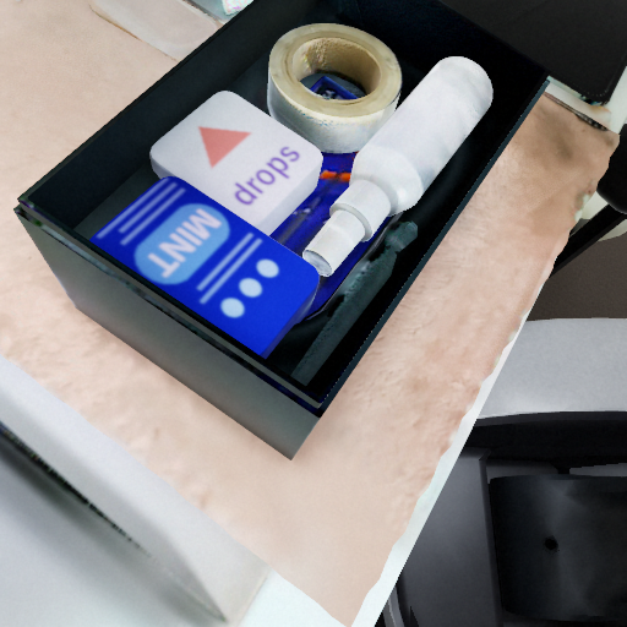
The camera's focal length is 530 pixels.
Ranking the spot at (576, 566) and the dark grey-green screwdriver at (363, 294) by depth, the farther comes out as the spot at (576, 566).
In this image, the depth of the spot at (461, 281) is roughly 26.1 centimeters.
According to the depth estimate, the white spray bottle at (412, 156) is 19.8 centimeters from the camera.
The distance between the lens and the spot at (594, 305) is 115.4 centimeters.
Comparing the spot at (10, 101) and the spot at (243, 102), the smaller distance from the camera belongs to the spot at (243, 102).
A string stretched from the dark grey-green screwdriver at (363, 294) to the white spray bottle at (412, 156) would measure 5.6 centimeters.
